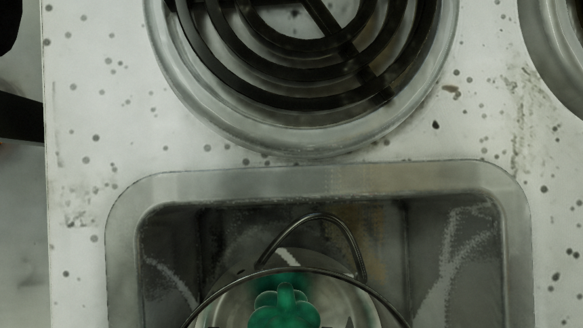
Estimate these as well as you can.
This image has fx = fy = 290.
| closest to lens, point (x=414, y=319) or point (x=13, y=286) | point (x=414, y=319) |
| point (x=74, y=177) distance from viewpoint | 12 cm |
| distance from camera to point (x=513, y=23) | 14 cm |
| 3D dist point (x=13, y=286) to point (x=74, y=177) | 81 cm |
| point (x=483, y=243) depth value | 14 cm |
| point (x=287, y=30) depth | 12 cm |
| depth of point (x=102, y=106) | 12 cm |
